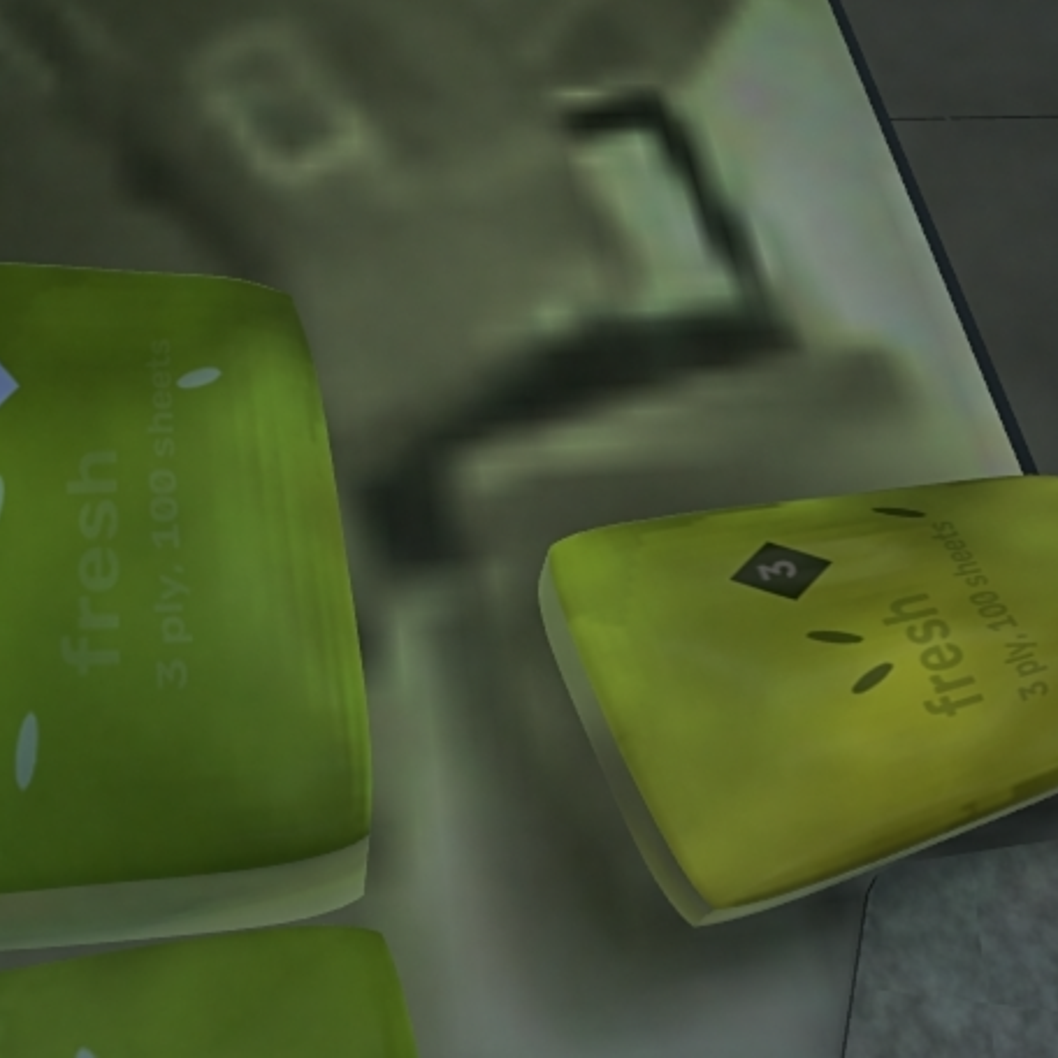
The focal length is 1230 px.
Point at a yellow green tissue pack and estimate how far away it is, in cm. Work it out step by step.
Location: (799, 639)
Edge pixels: (809, 499), (945, 839)
Apparent span = sqrt((945 - 809)^2 + (839 - 499)^2) = 366 px
True span ≈ 7.0 cm
Depth = focal length * true span / apparent span = 1230 * 7.0 / 366 = 23.5 cm
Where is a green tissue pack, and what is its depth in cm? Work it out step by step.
Location: (161, 541)
Edge pixels: (78, 267), (78, 944)
Apparent span = 944 - 267 = 677 px
True span ≈ 12.1 cm
Depth = focal length * true span / apparent span = 1230 * 12.1 / 677 = 22.0 cm
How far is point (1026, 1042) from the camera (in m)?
0.232
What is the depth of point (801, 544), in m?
0.252
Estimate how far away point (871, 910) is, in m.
0.243
